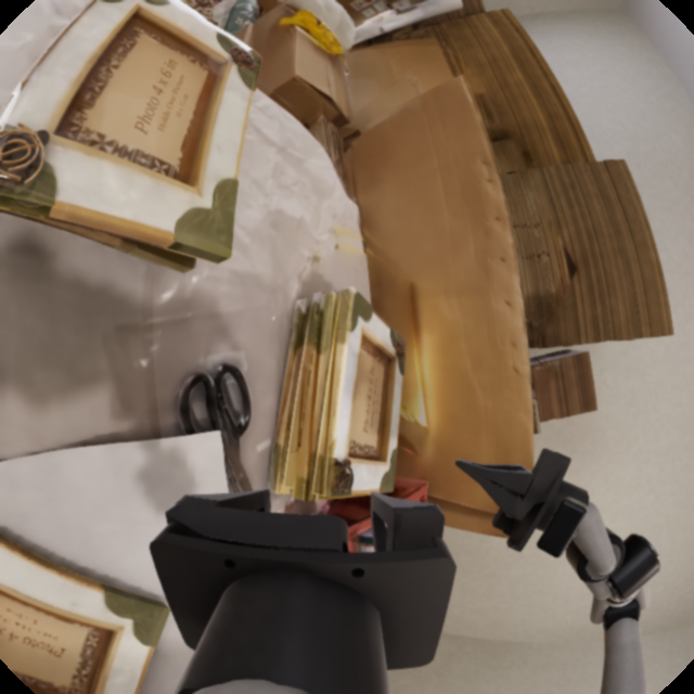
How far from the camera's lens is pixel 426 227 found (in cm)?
52.5

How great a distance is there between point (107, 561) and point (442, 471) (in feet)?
1.592

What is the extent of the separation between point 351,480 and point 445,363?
0.289 m

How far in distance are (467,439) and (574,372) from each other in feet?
1.638

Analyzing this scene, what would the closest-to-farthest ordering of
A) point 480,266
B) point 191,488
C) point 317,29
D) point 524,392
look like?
1. point 191,488
2. point 524,392
3. point 480,266
4. point 317,29

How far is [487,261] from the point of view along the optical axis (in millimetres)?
447

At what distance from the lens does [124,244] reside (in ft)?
0.532

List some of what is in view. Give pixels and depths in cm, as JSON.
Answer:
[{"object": "scissors", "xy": [235, 471], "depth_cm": 28.9}]

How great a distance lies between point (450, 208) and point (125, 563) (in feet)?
2.001

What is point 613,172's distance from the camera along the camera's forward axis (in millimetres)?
761

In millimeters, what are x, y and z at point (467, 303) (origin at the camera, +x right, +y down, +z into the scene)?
(196, -71, 492)

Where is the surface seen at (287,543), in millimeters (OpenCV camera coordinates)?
(-19, 64, 90)

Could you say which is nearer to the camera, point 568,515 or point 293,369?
point 568,515

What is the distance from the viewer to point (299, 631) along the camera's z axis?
0.056 metres

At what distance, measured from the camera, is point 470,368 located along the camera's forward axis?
49.0cm

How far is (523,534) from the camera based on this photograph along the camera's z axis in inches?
9.36

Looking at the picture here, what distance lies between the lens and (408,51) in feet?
2.787

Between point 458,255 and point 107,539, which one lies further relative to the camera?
point 458,255
